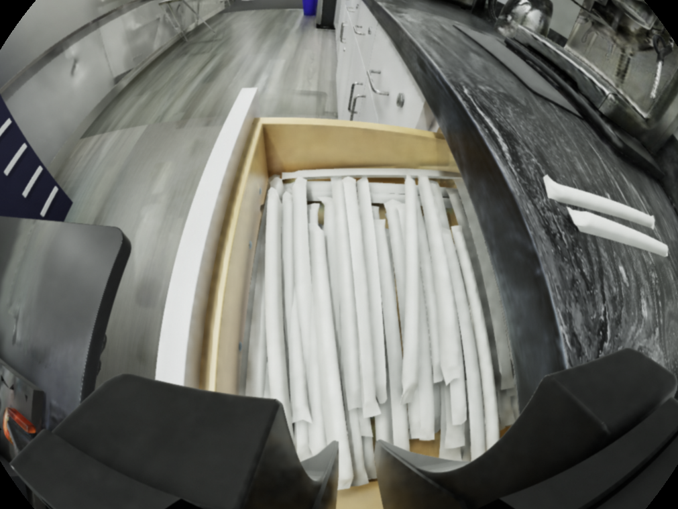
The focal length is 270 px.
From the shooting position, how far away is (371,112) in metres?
0.56

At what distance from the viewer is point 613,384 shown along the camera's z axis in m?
0.01

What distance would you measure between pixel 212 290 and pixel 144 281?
1061mm

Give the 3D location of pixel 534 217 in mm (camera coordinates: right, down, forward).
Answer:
(113, -21, 129)

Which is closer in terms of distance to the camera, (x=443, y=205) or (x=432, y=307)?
(x=432, y=307)

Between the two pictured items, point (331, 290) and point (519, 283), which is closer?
point (519, 283)

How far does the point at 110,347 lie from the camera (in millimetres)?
780

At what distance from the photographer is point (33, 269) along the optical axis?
0.483 feet

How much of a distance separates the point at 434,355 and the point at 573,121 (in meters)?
0.36

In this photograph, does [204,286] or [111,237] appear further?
[111,237]

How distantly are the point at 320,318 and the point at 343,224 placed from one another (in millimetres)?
96

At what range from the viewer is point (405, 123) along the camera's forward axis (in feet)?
1.13

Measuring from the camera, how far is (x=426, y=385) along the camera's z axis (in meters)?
0.20

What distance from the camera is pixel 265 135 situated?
0.861 ft

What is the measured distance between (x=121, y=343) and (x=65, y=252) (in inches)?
37.11

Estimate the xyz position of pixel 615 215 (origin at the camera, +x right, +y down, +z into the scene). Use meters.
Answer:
(0.244, -0.035, 0.152)

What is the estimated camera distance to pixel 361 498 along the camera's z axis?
0.14 m
